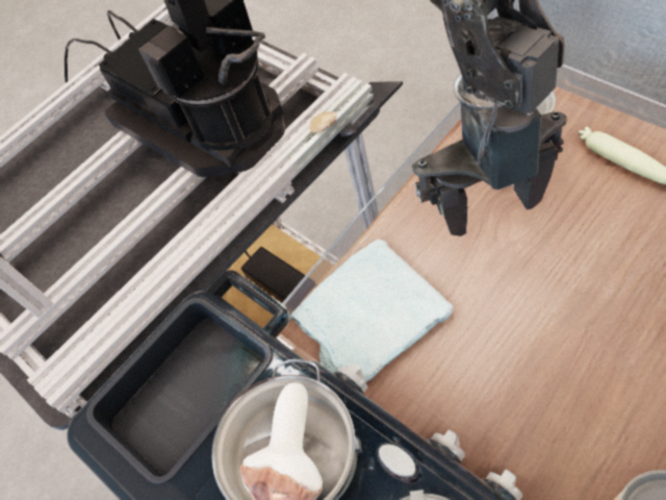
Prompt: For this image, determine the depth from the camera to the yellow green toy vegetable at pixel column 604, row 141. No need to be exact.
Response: 62 centimeters

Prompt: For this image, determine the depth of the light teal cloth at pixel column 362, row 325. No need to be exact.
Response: 57 centimeters

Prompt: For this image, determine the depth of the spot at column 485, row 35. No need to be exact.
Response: 33 centimeters

